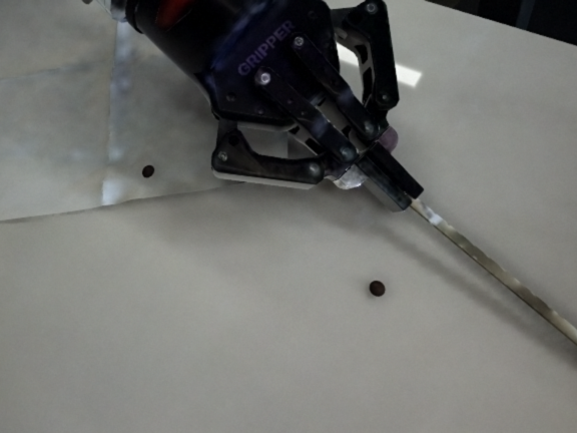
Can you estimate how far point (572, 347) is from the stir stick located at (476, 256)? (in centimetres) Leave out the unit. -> 6.4
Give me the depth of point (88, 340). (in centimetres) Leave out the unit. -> 33.1
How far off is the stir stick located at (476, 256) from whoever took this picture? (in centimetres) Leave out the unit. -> 28.3
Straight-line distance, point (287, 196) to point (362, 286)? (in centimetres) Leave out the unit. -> 7.2
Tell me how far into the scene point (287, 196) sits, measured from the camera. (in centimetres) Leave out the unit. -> 33.7
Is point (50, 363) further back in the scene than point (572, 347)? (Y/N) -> Y
